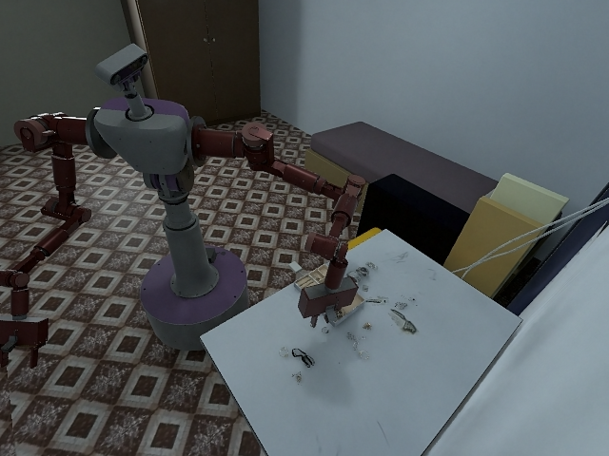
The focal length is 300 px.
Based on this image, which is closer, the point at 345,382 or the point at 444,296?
the point at 345,382

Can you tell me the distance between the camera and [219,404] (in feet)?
4.766

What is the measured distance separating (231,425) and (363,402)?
0.890m

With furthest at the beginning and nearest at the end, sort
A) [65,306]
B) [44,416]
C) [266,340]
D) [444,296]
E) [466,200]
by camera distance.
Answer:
[466,200] → [65,306] → [44,416] → [444,296] → [266,340]

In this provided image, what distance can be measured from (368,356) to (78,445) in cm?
135.4

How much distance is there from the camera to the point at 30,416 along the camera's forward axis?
135.8 cm

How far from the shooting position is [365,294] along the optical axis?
108.7 centimetres

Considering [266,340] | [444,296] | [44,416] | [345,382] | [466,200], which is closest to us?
[345,382]

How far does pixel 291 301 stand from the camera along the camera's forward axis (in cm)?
103.8

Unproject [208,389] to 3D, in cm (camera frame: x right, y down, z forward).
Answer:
(-48.2, 81.4, 150.2)

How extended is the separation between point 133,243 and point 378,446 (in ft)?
7.044

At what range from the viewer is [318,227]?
2.548 metres

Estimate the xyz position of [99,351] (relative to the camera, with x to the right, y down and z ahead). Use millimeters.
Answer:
(-1108, 666, 1608)

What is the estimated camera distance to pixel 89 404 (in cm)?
141.3

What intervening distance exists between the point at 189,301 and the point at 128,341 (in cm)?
47.7

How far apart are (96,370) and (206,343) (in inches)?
42.14

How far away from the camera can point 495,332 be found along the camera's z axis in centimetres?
100.1

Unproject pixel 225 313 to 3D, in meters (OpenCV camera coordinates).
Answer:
(-0.406, 0.440, 1.521)

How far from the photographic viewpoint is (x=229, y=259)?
5.850ft

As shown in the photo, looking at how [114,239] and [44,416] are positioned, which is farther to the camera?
[114,239]

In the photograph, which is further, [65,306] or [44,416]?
[65,306]

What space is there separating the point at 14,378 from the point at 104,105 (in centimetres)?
147.1

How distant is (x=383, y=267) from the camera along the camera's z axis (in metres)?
1.196
